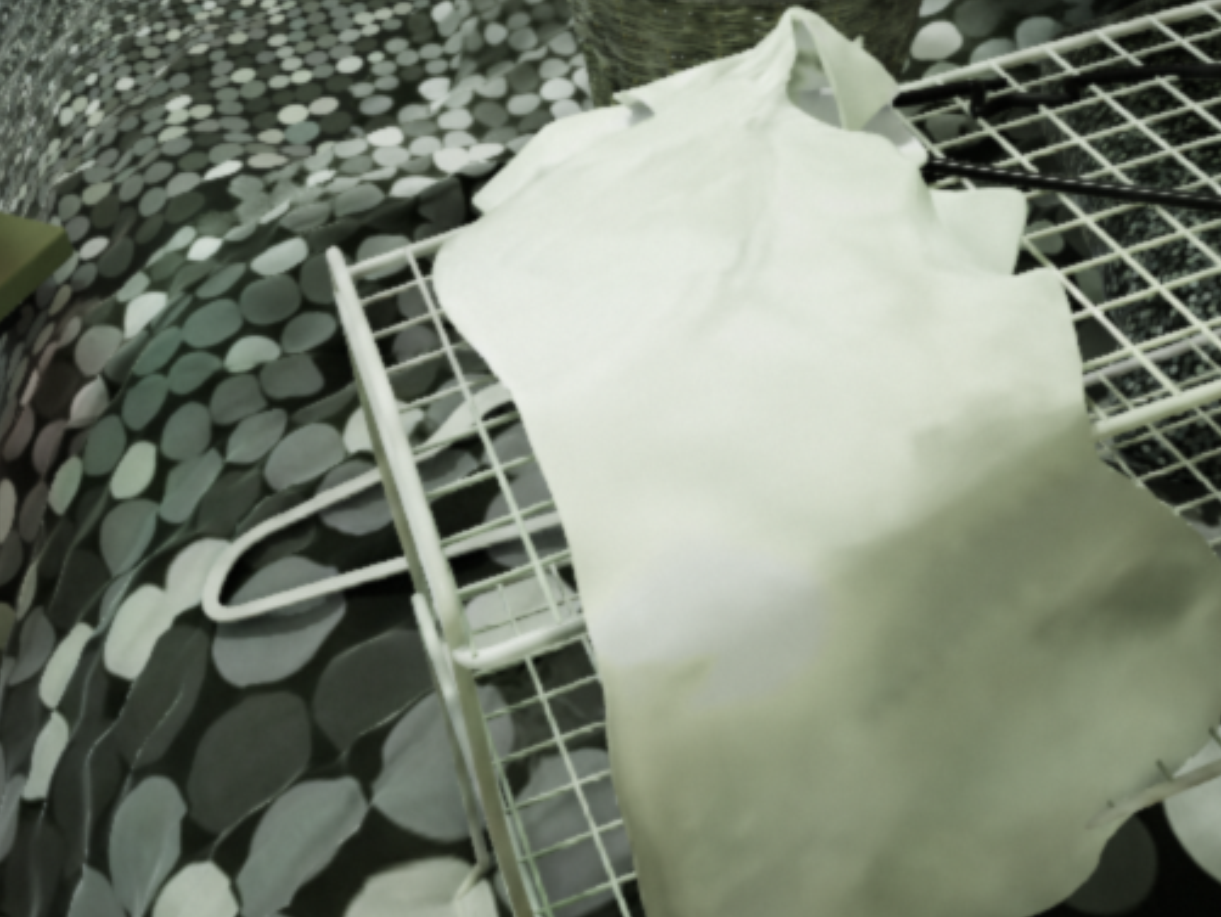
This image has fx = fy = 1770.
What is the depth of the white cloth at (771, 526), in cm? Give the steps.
Physical size ≈ 17.6 cm
Endpoints: (583, 614), (1082, 382)
Size in the image = sqrt((1082 - 583)^2 + (614 - 382)^2) = 550 px
Distance from the camera = focal length * physical size / size in the image = 1770 * 17.6 / 550 = 56.6 cm
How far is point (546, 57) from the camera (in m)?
1.50
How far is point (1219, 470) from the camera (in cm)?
103.3
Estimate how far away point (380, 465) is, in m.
0.77
